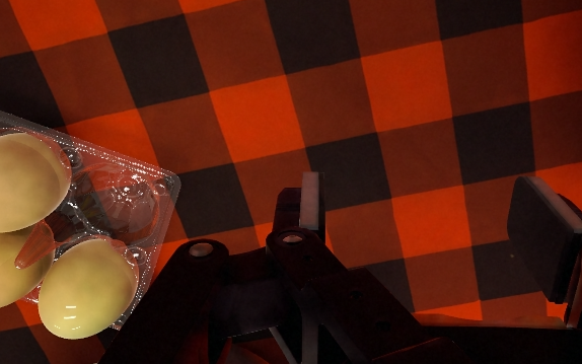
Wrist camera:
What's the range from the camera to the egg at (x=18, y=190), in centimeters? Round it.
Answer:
Depth: 24 centimeters.
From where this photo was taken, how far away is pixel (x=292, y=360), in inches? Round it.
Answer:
4 inches.
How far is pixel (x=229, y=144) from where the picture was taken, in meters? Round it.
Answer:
Around 0.29 meters.
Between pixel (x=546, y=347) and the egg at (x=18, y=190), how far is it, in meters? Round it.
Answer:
I get 0.23 meters.
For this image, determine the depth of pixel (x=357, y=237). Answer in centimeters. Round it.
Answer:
Its depth is about 30 centimeters.
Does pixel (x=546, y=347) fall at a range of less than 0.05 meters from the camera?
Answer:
No
